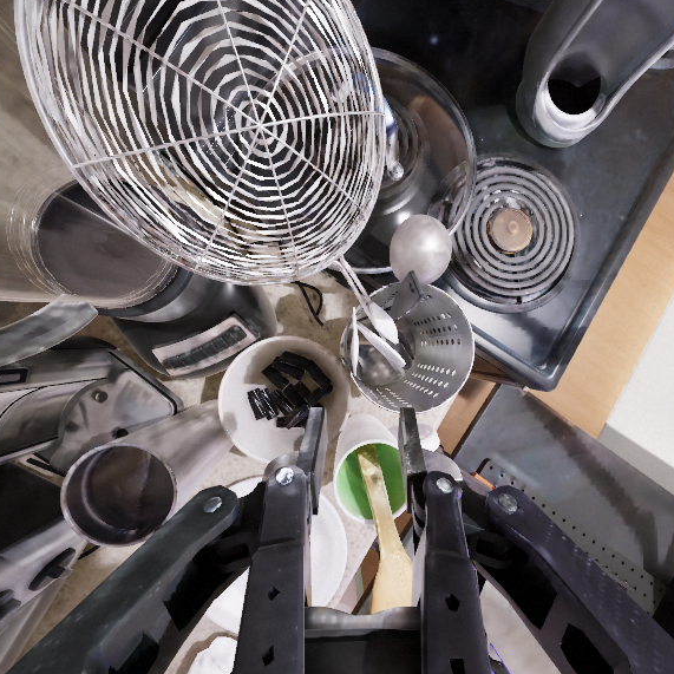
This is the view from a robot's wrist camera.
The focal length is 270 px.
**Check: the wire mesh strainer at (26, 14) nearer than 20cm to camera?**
Yes

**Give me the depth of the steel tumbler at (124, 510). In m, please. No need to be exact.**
Around 0.25m.

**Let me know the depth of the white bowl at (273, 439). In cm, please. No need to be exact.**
The white bowl at (273, 439) sits about 37cm away.

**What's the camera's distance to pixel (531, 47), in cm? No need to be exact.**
Its depth is about 38cm.

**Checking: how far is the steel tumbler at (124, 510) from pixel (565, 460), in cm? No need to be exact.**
Estimated: 67cm.

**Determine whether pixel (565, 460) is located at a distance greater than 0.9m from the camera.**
No

